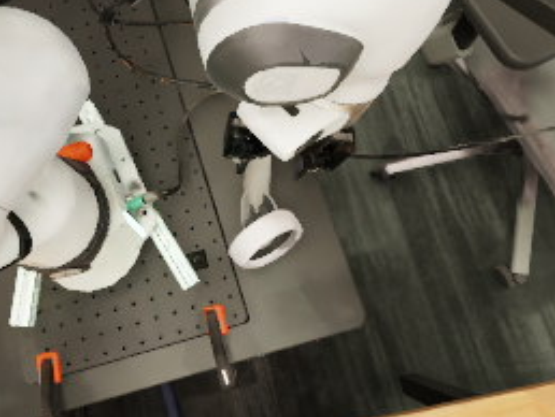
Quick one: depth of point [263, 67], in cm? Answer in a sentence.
Seen from the camera, point [263, 67] lies at a depth of 36 cm.
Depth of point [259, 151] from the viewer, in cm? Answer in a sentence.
The range from the camera to point [259, 151] is 59 cm.
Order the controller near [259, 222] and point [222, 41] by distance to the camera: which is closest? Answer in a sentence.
When the controller near [259, 222] and point [222, 41] are compared by distance to the camera, the closer is point [222, 41].
